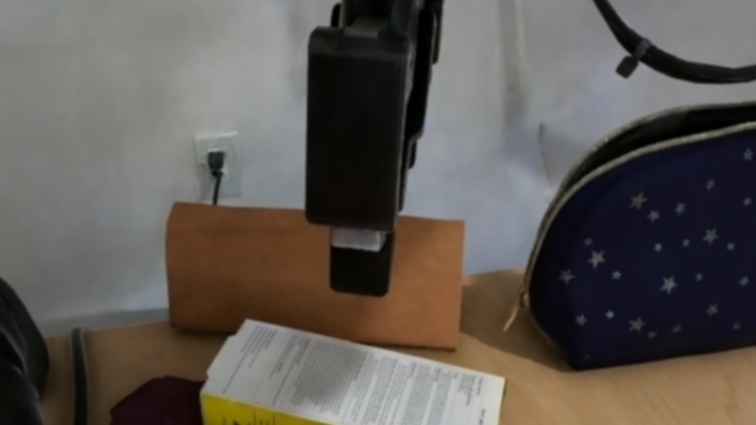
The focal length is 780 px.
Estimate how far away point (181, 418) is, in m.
0.379
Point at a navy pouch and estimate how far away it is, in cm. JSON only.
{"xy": [744, 196], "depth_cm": 39.4}
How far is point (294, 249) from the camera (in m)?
0.418
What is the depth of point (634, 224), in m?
0.382
